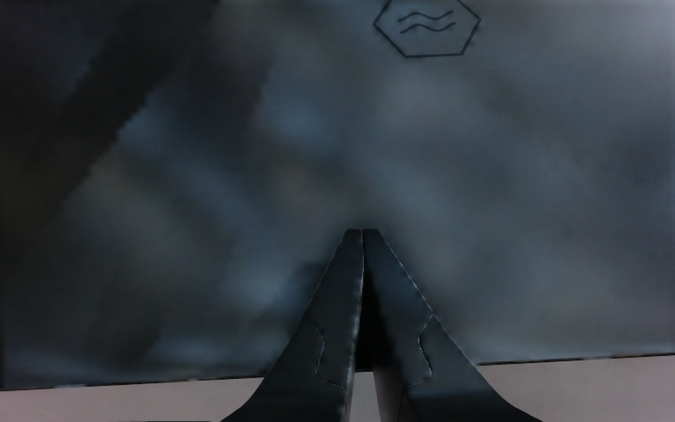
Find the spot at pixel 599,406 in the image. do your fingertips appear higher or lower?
higher
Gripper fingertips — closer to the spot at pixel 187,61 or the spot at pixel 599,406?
spot at pixel 187,61
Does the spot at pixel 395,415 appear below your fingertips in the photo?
yes
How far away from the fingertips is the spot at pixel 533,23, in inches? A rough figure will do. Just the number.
5
